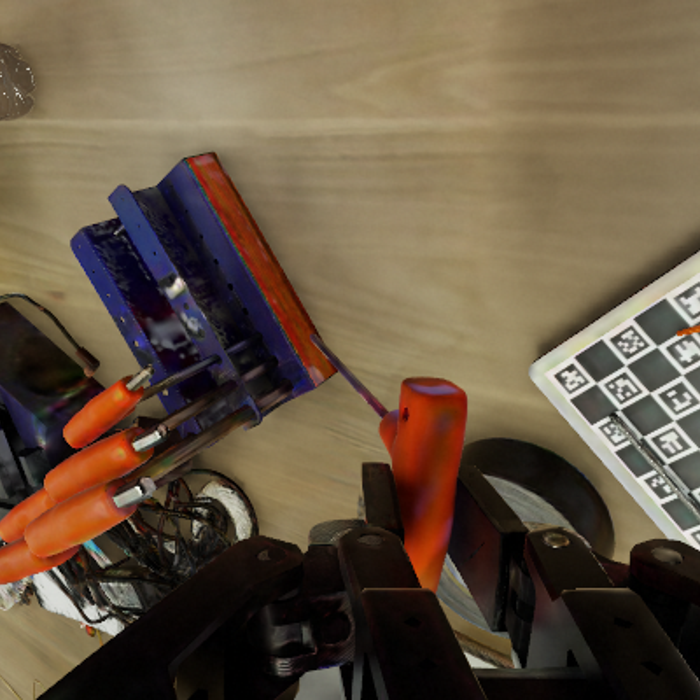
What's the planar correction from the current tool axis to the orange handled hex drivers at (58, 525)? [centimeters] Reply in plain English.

In the wrist camera view, aligning the jaws with the orange handled hex drivers at (58, 525) takes a move of 14.8 cm to the left and 8.5 cm down.

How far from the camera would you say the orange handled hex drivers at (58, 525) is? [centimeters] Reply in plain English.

The distance between the lens and the orange handled hex drivers at (58, 525) is 33.0 cm.

